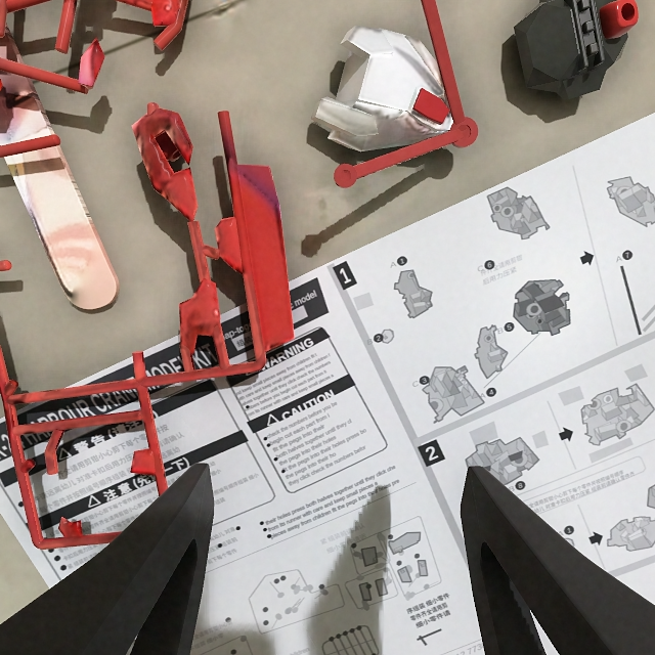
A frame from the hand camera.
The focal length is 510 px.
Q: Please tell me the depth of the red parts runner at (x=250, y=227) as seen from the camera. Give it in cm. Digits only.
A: 12.6
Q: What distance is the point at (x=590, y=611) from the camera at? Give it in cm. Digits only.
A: 6.2
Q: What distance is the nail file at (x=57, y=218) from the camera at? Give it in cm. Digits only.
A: 13.7
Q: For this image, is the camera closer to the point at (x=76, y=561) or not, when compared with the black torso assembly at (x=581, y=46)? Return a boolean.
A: false
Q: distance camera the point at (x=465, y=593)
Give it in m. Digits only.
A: 0.164
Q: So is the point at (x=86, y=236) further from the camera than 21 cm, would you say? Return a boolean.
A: false
